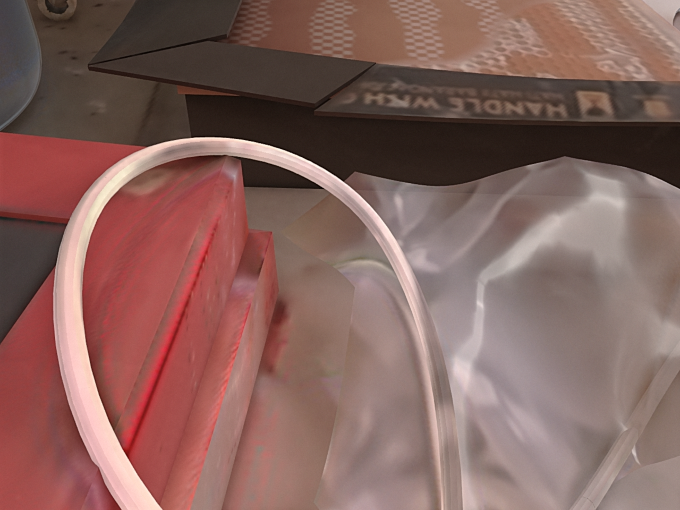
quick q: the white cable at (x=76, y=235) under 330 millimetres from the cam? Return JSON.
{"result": true}
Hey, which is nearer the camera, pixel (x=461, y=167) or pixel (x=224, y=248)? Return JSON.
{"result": "pixel (x=224, y=248)"}
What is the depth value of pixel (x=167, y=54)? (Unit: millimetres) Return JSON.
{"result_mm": 371}
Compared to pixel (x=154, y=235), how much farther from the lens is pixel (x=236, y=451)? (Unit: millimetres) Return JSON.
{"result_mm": 51}
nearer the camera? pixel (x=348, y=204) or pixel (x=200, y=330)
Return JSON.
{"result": "pixel (x=200, y=330)"}
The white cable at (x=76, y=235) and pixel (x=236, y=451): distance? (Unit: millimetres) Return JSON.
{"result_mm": 135}
